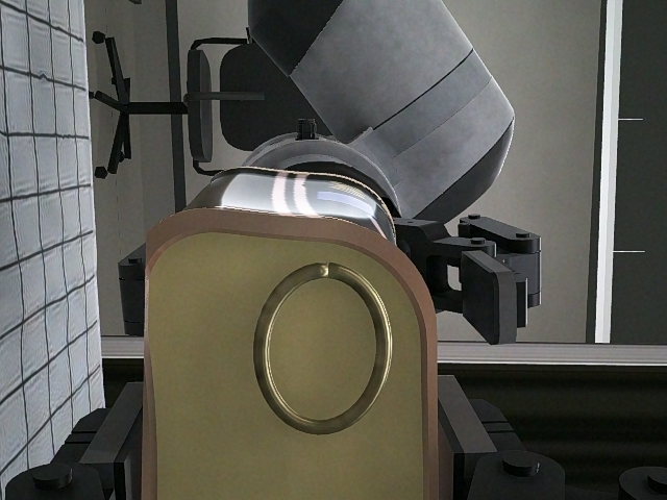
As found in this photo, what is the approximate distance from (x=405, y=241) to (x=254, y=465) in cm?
17.4

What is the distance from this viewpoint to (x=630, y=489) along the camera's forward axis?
0.346 feet

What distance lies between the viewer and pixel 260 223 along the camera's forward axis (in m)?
0.112

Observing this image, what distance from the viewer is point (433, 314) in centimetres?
11.7

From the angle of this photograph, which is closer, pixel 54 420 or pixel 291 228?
pixel 291 228

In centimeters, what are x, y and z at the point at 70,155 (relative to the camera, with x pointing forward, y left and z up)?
(59.9, 19.7, 7.1)

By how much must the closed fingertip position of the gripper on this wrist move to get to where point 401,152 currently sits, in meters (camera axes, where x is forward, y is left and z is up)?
(0.290, -0.045, 0.089)

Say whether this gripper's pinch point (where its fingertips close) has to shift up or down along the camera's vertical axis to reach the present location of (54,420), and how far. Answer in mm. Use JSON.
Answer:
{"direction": "down", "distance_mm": 82}

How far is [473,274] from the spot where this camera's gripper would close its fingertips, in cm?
11.6

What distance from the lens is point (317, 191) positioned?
181 mm

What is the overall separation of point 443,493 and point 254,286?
45mm

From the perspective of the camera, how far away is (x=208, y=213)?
0.112 meters

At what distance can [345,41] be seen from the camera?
0.424 m

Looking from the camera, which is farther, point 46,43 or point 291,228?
point 46,43

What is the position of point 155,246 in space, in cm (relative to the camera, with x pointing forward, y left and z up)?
(11.2, 2.5, 0.1)

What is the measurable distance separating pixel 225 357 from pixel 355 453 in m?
0.025

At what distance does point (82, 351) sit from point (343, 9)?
35.3 centimetres

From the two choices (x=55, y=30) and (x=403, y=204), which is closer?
(x=403, y=204)

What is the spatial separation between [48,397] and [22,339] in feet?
0.222

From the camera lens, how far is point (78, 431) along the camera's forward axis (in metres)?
0.137

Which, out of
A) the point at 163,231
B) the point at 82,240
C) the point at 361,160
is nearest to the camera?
the point at 163,231

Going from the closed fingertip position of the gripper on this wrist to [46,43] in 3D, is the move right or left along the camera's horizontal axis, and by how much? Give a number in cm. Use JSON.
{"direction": "left", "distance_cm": 18.8}

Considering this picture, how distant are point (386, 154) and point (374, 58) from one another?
5.2 centimetres

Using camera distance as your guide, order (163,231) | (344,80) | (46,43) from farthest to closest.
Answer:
(46,43) → (344,80) → (163,231)

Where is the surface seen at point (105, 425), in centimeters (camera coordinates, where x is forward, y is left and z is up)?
(12.9, 3.7, -2.8)

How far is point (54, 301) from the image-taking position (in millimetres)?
554

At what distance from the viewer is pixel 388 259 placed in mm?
114
